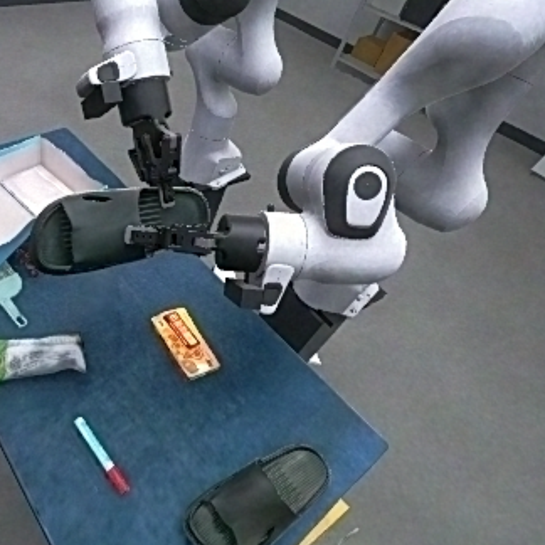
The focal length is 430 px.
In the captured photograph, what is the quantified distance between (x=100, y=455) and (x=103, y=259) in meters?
0.347

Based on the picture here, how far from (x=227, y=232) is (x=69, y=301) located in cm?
46.9

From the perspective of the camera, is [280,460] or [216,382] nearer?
[280,460]

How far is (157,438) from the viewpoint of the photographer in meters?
0.730

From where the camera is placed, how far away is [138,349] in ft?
2.709

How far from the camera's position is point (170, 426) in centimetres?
75.4

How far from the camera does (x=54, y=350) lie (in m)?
0.694

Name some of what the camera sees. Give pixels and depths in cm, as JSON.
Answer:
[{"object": "yellow food box", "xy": [174, 330], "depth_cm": 87.1}]

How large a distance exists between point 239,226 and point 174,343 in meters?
0.395

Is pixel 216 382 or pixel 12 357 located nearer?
pixel 12 357

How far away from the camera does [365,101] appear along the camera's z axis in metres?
0.660

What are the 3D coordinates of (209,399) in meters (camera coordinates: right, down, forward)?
(-0.118, 0.240, 0.821)

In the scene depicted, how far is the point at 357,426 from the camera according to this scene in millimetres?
917

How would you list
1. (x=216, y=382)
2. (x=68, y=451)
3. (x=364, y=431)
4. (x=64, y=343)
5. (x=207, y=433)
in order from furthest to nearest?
(x=364, y=431), (x=216, y=382), (x=207, y=433), (x=64, y=343), (x=68, y=451)

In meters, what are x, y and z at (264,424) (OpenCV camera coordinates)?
(-0.019, 0.280, 0.836)

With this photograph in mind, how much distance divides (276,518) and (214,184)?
859mm

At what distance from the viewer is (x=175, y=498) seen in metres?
0.682

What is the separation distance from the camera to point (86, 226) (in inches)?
19.98
